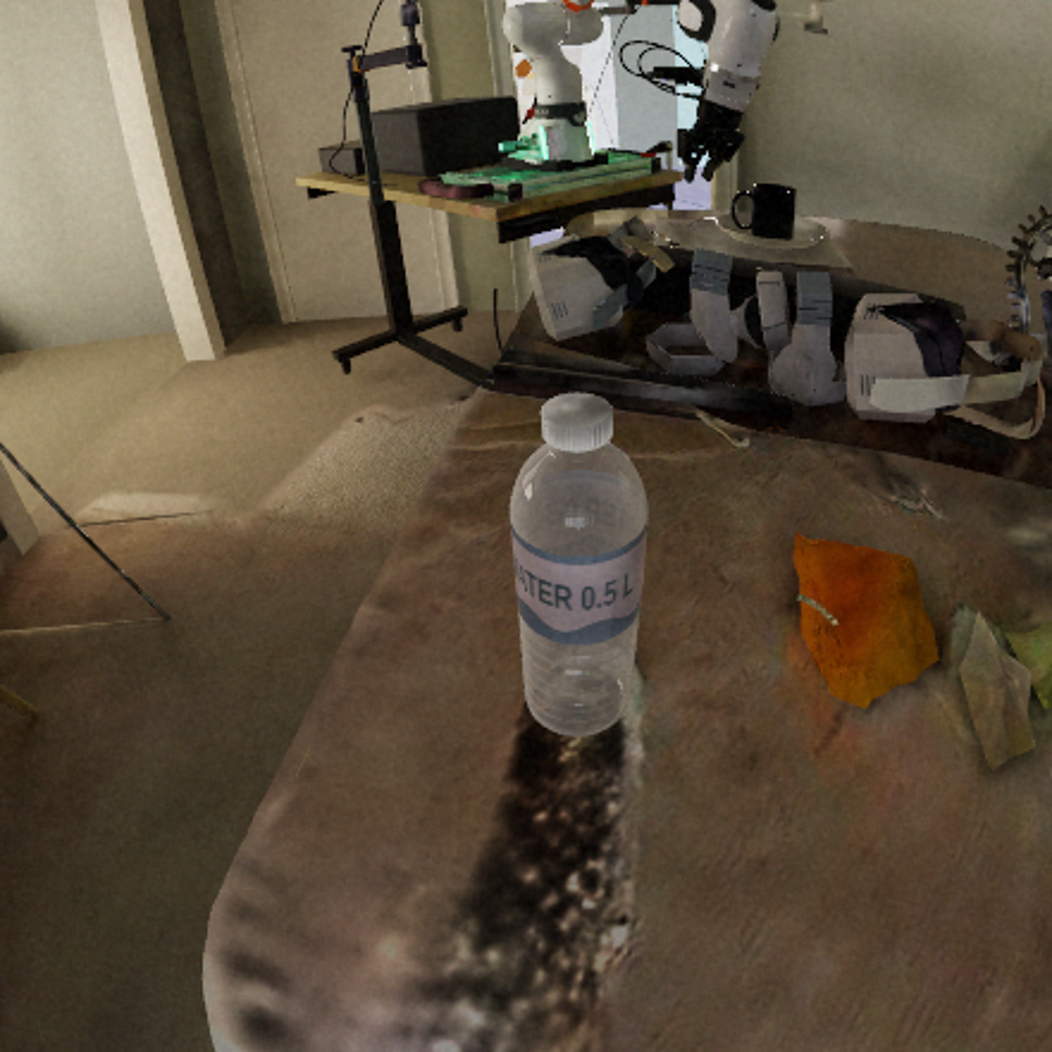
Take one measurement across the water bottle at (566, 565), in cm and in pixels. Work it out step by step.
Physical span: about 5.8 cm
Opposite edges: (515, 565), (643, 565)
Span in the image = 643 - 515 = 128 px
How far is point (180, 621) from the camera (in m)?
1.587
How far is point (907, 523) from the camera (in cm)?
44.1
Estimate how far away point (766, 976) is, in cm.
21.7
